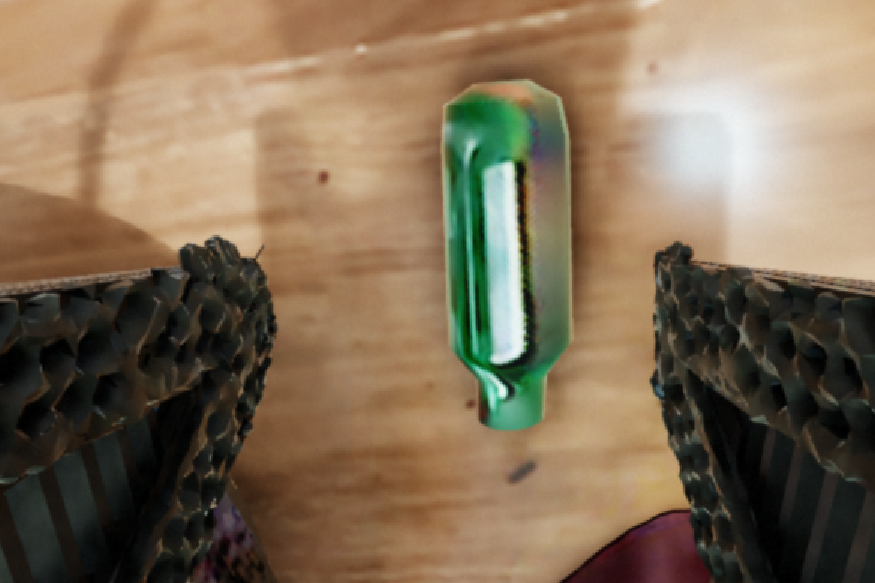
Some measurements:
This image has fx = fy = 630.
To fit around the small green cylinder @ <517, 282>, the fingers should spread 0.026 meters.
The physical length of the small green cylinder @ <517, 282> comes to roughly 0.073 meters.
